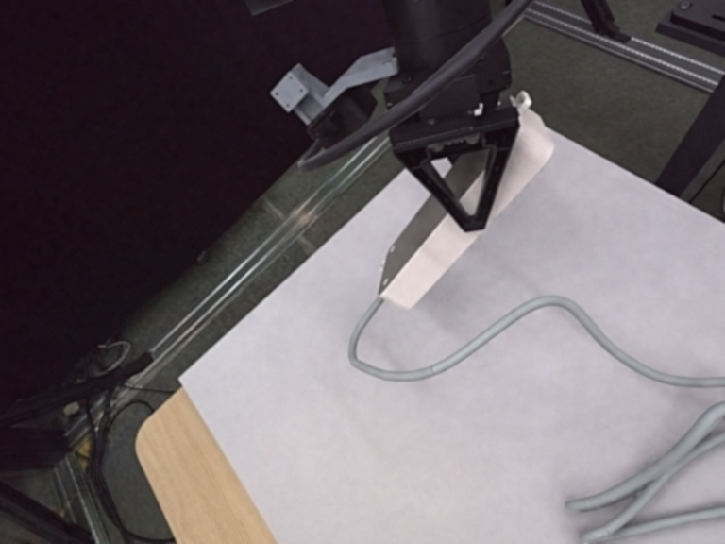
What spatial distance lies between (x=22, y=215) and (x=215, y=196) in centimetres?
46.5

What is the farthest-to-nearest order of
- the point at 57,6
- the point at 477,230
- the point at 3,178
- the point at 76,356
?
the point at 76,356 > the point at 3,178 > the point at 57,6 > the point at 477,230

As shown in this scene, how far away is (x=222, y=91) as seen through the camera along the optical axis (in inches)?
42.07

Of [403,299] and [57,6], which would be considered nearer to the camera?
[403,299]

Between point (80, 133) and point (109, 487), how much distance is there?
3.114 ft

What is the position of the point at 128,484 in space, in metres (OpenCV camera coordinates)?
(-0.650, 0.592, 1.126)

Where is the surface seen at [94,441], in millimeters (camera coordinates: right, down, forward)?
(-786, 498, 1189)

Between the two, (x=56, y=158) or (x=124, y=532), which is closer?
(x=56, y=158)

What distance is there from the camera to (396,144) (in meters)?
0.22

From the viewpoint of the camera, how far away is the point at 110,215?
1.07 m

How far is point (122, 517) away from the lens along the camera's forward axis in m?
1.10

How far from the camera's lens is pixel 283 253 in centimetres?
128.2

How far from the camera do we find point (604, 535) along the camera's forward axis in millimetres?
291

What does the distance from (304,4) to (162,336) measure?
3.412 feet

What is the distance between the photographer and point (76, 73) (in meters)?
0.84

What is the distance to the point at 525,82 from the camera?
1279 mm

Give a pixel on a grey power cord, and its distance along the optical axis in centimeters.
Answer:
(680, 456), 24.2 centimeters

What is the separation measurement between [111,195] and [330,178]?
619mm
